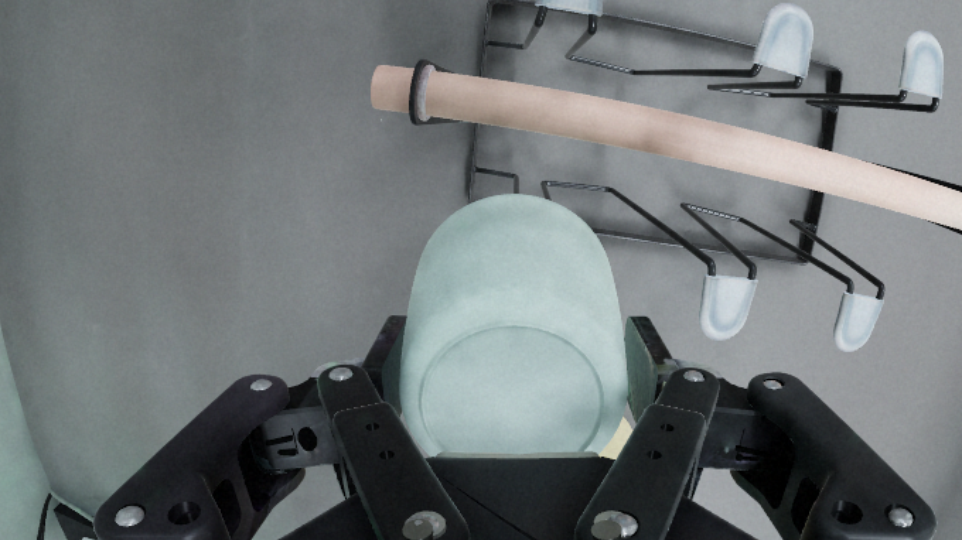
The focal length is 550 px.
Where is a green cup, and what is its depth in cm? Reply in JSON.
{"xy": [529, 347], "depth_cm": 12.3}
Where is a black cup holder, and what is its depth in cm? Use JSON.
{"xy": [474, 101], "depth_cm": 15.0}
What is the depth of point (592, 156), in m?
0.330
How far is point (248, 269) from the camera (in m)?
0.362
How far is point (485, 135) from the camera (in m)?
0.330
